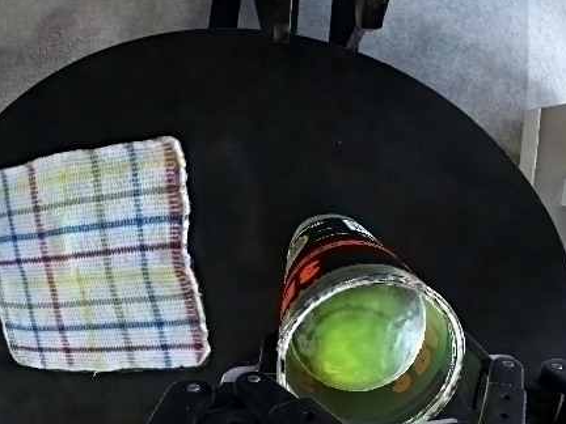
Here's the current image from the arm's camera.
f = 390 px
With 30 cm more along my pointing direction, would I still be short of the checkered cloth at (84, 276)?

Nope.

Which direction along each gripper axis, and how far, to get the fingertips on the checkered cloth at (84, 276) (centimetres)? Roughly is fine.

26 cm left / 3 cm down / 22 cm forward.

